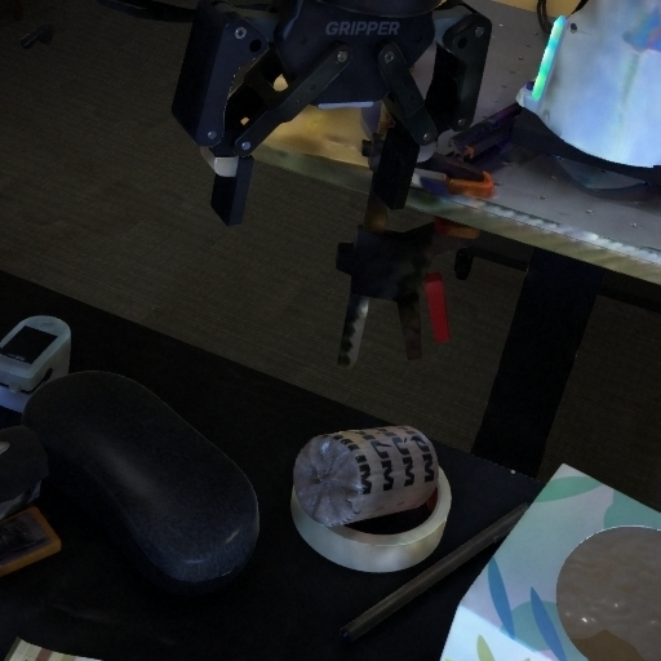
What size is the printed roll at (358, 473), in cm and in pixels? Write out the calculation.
Actual span ≈ 8.8 cm
Edge pixels: (294, 488), (436, 456)
Span in pixels = √((436 - 294)² + (488 - 456)²) = 146 px
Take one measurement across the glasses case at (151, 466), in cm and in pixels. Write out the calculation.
Actual span ≈ 7.5 cm
Edge pixels: (96, 522), (192, 427)
Span in pixels = √((192 - 96)² + (522 - 427)²) = 135 px
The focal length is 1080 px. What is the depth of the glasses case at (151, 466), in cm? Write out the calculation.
Distance from the camera = focal length × actual span / span in pixels = 1080 × 7.5 / 135 = 60.0 cm
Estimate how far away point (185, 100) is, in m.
0.469
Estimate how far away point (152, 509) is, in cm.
57.5
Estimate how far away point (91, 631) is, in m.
0.561
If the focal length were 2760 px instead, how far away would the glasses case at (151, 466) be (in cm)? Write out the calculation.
Distance from the camera = focal length × actual span / span in pixels = 2760 × 7.5 / 135 = 153.3 cm
